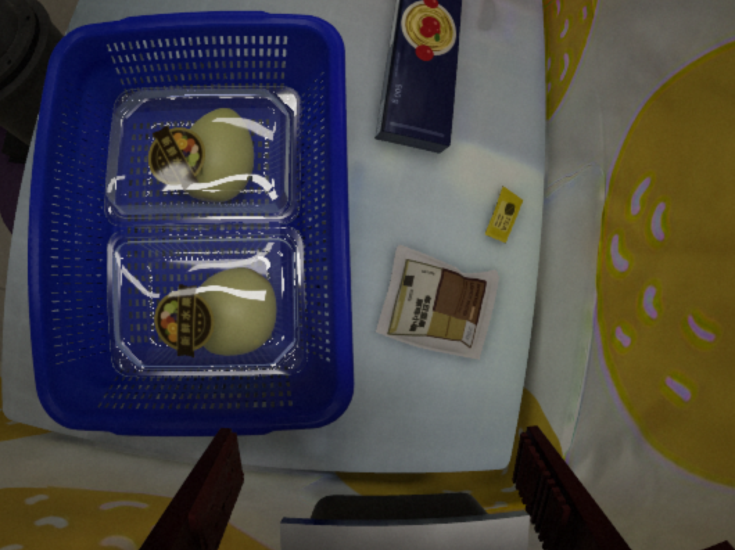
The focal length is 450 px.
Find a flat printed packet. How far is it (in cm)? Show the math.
Pixel: (427, 312)
Opposite edges: (427, 348), (448, 264)
Size in pixels = sqrt((448 - 427)^2 + (348 - 264)^2) = 87 px
Physical size: about 9.1 cm
Depth = focal length * physical size / size in pixels = 450 * 9.1 / 87 = 47.1 cm
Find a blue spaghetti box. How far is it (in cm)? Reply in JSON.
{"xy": [426, 125], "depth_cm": 44.4}
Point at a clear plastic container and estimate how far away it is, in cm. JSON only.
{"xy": [232, 130], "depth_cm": 35.6}
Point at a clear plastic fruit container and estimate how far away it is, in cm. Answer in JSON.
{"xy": [260, 291], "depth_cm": 35.7}
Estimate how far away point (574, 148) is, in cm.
45.9
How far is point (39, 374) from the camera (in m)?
0.285
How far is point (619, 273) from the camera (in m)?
0.367
